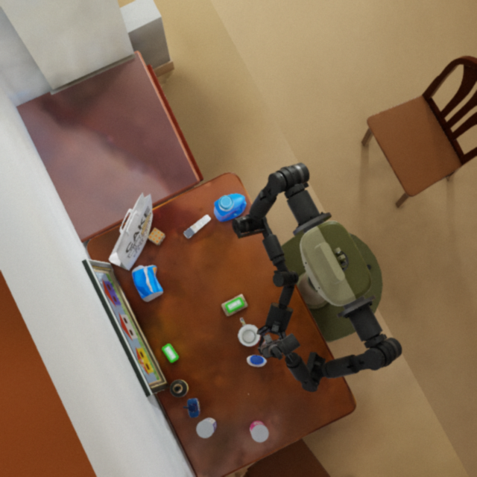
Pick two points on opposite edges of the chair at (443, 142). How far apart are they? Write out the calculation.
Physical span ≈ 42.1 cm
Edge pixels: (413, 98), (460, 168)
Span in pixels = √((460 − 413)² + (168 − 98)²) = 84 px
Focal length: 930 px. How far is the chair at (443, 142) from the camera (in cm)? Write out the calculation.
Distance from the camera = focal length × physical span / span in pixels = 930 × 42.1 / 84 = 466.1 cm
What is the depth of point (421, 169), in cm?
464.1
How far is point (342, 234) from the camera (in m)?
3.569
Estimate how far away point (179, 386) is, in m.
3.959
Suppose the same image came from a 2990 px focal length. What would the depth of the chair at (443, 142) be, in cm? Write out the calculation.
Distance from the camera = focal length × physical span / span in pixels = 2990 × 42.1 / 84 = 1498.6 cm
